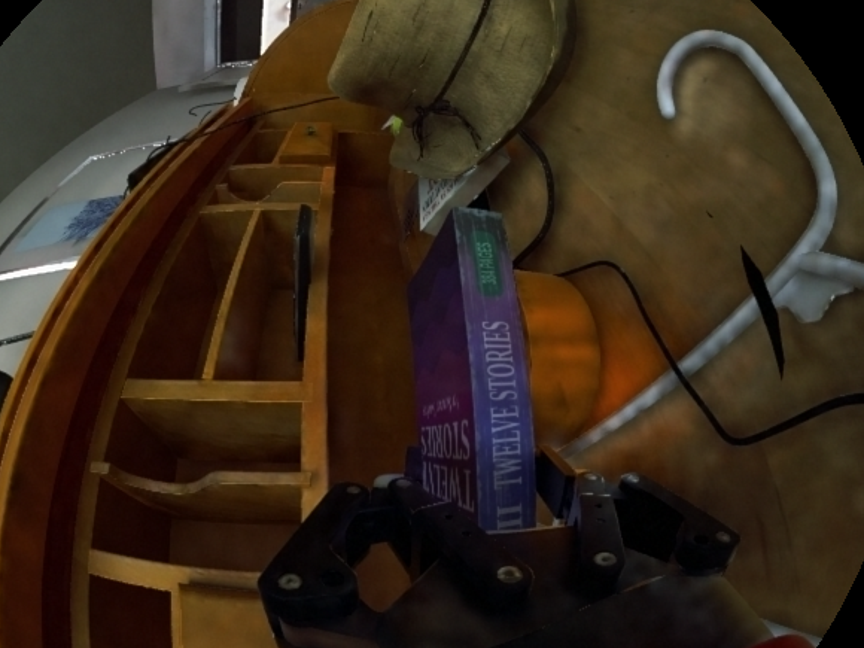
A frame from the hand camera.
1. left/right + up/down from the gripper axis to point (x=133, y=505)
The in-plane displacement from the gripper axis to point (x=133, y=505) amounts to 264 millimeters left and 79 millimeters down.
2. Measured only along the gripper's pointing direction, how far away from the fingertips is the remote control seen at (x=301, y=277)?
Approx. 154 millimeters.
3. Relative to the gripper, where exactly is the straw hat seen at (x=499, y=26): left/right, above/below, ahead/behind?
31 millimeters right, 281 millimeters up and 30 millimeters forward in the hand's frame.
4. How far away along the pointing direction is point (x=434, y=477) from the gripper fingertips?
Roughly 37 millimeters.
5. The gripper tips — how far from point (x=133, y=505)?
278 millimeters, roughly.
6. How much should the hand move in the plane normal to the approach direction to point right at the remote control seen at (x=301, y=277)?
Aligning the claw with the remote control seen at (x=301, y=277) in the tool frame takes 129 millimeters left and 105 millimeters up.
